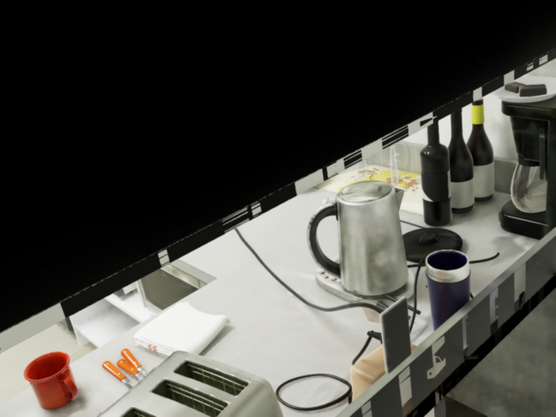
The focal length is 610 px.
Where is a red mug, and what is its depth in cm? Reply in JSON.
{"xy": [61, 384], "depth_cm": 122.2}
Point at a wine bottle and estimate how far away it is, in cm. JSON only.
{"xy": [436, 191], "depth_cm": 161.6}
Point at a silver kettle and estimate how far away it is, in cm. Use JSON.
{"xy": [379, 262], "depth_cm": 133.0}
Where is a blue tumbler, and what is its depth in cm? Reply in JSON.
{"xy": [443, 295], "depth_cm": 115.7}
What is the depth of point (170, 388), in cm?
99.0
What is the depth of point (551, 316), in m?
1.859
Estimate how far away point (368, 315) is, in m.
1.097
